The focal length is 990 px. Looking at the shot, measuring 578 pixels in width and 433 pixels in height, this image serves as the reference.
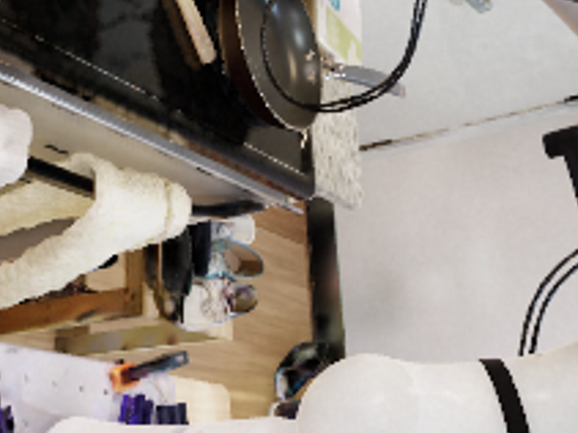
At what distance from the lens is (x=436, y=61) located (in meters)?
2.61

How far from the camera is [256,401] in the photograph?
2.85 metres

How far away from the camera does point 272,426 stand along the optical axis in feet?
2.72

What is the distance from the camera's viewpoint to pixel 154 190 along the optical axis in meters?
1.08

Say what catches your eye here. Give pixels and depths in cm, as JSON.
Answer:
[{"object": "cream towel", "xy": [152, 201], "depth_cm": 106.6}]

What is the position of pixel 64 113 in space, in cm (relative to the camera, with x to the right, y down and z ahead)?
(-22.2, -10.1, 95.6)

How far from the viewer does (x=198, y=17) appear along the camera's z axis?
43.24 inches

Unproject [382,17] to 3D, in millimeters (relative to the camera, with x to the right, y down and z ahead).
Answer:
(212, -466, 2354)

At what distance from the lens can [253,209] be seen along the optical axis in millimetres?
1286

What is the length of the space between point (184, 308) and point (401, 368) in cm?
105.4

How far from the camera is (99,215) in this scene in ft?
3.28

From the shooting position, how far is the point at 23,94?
90.1cm
